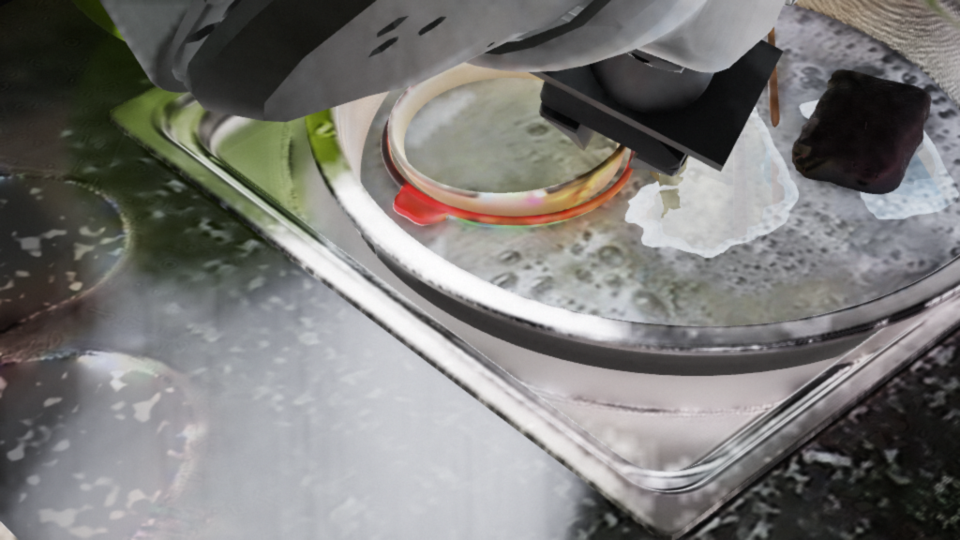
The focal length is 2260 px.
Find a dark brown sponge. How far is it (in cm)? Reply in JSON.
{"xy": [883, 124], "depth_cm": 109.6}
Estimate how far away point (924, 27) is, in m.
1.14
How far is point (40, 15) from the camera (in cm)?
112.8
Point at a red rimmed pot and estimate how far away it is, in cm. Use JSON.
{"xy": [405, 201], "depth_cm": 107.0}
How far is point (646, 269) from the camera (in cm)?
104.1
